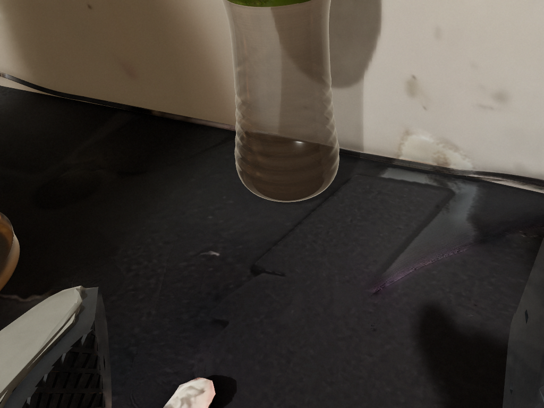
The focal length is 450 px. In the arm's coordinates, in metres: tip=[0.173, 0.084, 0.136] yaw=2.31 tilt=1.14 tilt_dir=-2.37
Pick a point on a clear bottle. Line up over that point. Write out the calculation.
Clear bottle: pixel (281, 168)
Going straight down, the gripper lands: below the picture
Gap right in the picture ~ -0.008 m
Gap up in the picture ~ 0.211 m
Picture right, in the arm's axes = (cos(yaw), sin(yaw)) = (cos(2.31), sin(2.31)) = (-0.674, 0.739)
Picture up, in the arm's axes = (-sin(yaw), cos(yaw)) = (-0.739, -0.674)
Move = gap right * picture right + gap up * picture up = -0.008 * (-0.674, 0.739) + 0.211 * (-0.739, -0.674) = (-0.151, -0.148) m
Target = tip + move = (0.173, 0.084) + (-0.151, -0.148) = (0.022, -0.064) m
Distance to move = sqrt((-0.151)**2 + (-0.148)**2) = 0.211 m
Lined up before moving (within 0.02 m)? 0.211 >= 0.02, so no
